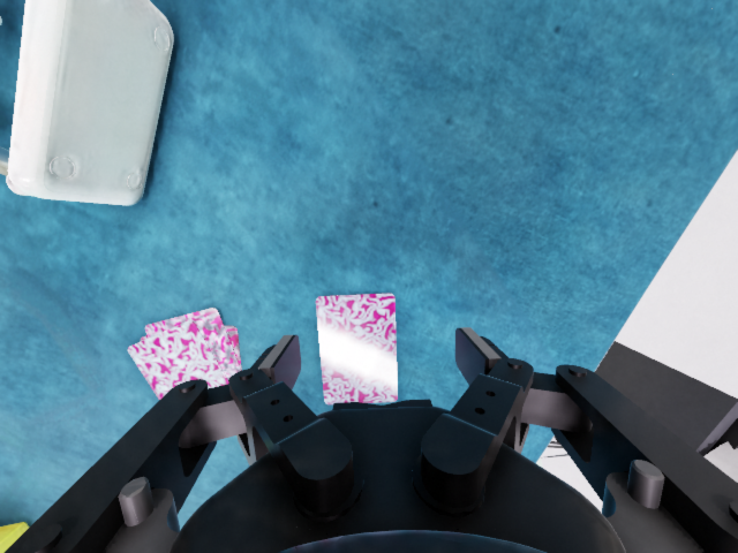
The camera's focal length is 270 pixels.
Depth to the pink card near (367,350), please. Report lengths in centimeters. About 19.8 centimeters from the camera.
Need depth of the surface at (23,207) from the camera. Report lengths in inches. 7.1 inches or so.
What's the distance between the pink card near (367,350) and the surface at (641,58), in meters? 0.257 meters or so.
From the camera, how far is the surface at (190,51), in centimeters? Looks like 16.4 centimeters.
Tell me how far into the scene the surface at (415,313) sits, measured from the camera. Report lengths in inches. It's roughly 7.7 inches from the lens.
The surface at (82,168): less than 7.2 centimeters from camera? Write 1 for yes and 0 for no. 0
